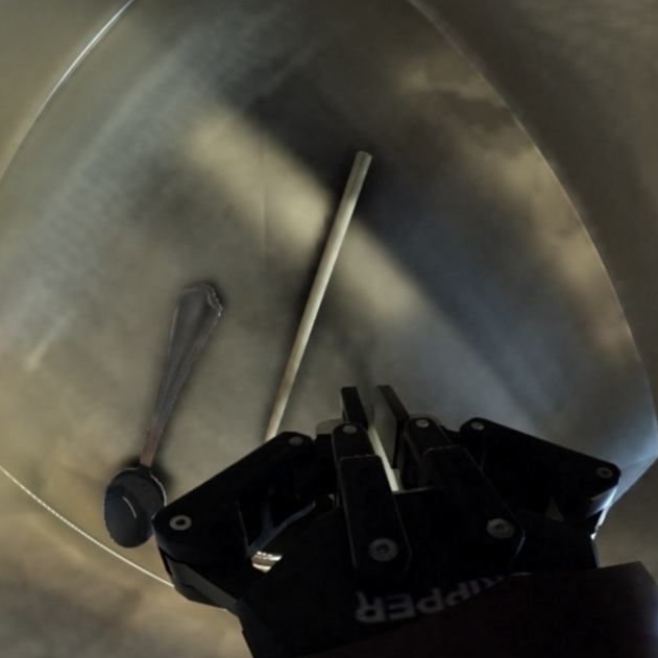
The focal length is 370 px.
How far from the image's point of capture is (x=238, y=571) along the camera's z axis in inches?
2.71

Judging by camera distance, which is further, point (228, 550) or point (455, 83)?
point (455, 83)

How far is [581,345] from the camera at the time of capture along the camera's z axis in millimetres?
204

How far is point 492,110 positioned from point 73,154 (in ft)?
0.694

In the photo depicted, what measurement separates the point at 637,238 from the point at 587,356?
9.6 centimetres

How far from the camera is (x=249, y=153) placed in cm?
15.0

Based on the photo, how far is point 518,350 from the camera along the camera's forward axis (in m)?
0.200

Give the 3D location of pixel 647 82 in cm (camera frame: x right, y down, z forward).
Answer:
(10.7, -7.8, 6.9)

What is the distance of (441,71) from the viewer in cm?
14.2

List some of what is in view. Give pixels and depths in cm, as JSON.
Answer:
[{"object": "long stick", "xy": [357, 171], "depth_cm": 15.0}, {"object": "metal spoon", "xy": [202, 306], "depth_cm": 16.9}]

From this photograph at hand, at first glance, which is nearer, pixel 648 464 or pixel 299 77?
pixel 299 77

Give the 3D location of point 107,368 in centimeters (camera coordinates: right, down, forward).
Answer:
(-12.3, 2.4, 18.0)

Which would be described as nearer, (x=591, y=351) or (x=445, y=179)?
(x=445, y=179)

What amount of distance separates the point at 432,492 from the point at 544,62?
16.3 centimetres

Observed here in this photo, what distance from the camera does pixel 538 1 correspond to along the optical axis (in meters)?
0.077

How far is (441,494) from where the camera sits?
0.085 metres

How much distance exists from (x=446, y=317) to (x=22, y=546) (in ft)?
1.092

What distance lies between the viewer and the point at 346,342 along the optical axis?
188 millimetres
